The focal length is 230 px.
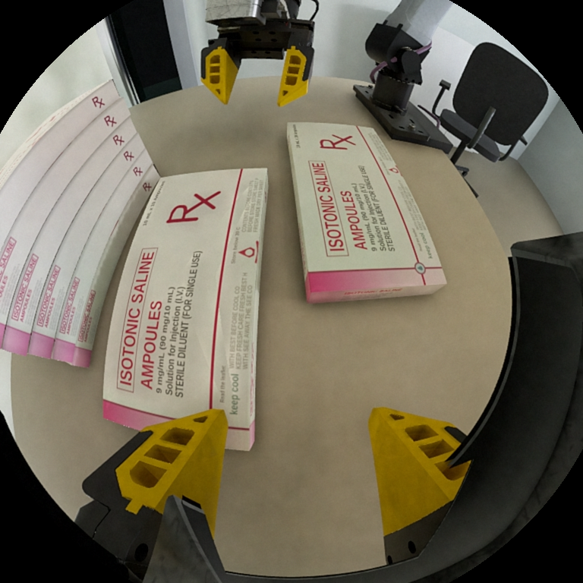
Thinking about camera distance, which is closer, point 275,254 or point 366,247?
point 366,247

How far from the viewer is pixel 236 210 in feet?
0.556

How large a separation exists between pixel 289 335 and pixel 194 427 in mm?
97

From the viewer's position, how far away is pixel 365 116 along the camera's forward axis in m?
0.288

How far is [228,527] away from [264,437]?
91mm

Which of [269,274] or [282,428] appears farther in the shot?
[269,274]

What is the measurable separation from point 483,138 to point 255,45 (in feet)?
5.520

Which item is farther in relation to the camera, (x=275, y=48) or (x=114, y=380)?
(x=275, y=48)

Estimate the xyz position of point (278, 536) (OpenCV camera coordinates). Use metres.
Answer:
(-0.009, 0.185, 0.100)

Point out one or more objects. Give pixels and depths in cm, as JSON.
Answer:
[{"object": "medicine box", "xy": [362, 184], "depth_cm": 18.6}]

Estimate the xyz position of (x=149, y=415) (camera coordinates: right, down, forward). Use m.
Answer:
(-0.092, 0.080, 0.112)

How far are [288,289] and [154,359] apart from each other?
109 mm

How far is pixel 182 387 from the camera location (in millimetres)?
121

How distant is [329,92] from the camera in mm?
325

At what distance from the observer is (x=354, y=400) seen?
5.66 inches

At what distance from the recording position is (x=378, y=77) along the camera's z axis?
227 mm

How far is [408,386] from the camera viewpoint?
0.483 feet

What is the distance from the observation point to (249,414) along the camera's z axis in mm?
118
